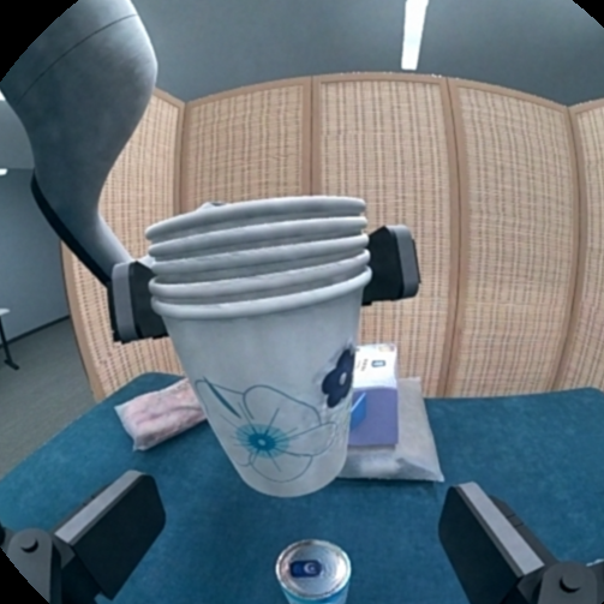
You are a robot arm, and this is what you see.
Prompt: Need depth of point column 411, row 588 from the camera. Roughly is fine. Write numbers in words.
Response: Seven inches.

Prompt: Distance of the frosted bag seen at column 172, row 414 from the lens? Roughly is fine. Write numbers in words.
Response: Nineteen inches.

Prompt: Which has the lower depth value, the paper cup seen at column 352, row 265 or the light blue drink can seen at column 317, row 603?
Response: The paper cup.

